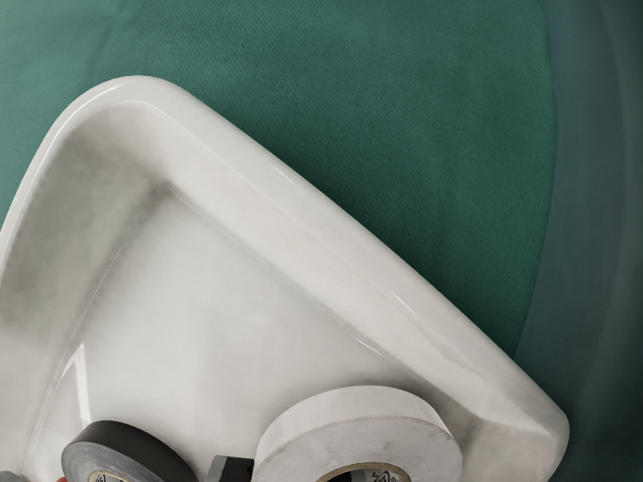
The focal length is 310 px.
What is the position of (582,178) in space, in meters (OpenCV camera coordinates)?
(0.114, -0.028, 0.103)

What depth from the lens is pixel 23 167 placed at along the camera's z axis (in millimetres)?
99

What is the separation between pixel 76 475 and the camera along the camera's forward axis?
0.281ft

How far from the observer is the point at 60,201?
0.07 metres

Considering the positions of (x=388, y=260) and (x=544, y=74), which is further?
(x=544, y=74)

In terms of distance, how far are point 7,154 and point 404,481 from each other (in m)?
0.23

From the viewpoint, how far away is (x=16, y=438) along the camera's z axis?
8.9cm

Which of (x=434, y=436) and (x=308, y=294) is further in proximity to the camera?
(x=308, y=294)

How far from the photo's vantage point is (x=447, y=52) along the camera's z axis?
11.2cm

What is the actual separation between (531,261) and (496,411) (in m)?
0.07

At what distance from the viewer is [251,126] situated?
108mm

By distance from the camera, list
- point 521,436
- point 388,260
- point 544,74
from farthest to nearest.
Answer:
point 544,74 → point 521,436 → point 388,260

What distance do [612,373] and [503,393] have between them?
64 mm

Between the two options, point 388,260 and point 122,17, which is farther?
point 122,17

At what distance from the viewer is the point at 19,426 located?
8.9 centimetres

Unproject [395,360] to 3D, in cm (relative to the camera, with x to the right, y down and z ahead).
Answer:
(2.9, 4.6, 11.3)

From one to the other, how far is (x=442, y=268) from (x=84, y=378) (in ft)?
0.53

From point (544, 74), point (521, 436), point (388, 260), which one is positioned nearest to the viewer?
point (388, 260)

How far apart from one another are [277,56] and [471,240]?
0.344 ft

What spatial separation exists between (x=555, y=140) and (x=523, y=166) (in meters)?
0.03

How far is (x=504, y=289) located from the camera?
0.390 feet

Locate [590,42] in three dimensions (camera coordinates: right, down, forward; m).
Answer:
(0.135, -0.099, 0.093)

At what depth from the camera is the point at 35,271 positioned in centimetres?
7.4
